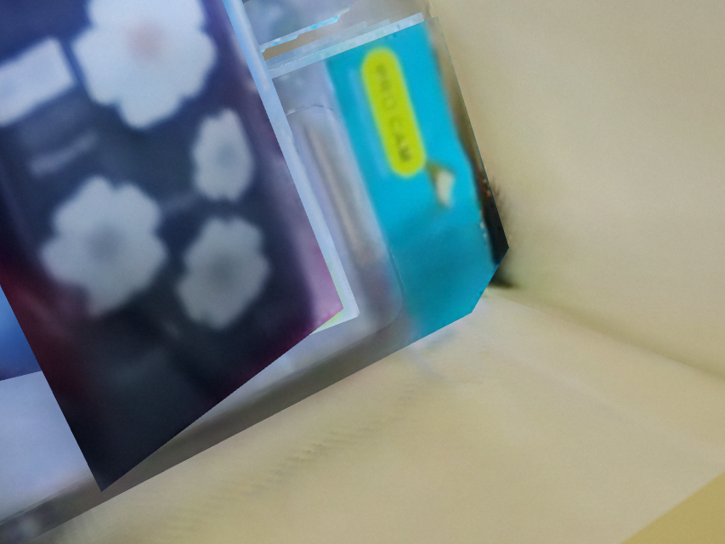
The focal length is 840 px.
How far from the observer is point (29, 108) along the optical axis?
0.20 meters

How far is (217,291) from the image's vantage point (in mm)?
216

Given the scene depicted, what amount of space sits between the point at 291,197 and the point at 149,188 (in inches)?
1.43

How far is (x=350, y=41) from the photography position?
0.27 meters

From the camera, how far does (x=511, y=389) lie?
0.25m

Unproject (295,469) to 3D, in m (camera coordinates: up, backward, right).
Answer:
(-0.057, -0.245, -0.020)

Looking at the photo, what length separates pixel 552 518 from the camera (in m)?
0.19

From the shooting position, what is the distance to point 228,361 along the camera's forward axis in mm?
218

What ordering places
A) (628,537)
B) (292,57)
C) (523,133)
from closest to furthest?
(628,537), (523,133), (292,57)

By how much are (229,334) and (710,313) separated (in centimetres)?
12.2

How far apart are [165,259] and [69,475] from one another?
0.240 ft

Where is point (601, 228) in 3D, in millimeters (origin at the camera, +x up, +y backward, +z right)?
(12, -240, 68)

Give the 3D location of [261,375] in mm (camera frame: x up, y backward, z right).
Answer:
(-31, -255, -30)

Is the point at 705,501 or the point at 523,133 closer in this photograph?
the point at 705,501

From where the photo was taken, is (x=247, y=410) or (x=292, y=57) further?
(x=292, y=57)

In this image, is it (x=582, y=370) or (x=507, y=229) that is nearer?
(x=582, y=370)

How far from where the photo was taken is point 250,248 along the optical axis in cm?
21.9

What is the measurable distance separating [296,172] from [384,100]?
0.146 feet

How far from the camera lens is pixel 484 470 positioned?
213 millimetres

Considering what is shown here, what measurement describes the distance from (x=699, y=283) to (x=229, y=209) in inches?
4.74

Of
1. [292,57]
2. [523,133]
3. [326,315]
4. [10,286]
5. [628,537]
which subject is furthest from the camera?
[292,57]

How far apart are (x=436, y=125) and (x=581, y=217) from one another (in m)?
0.06

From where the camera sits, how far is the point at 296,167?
23.5 centimetres
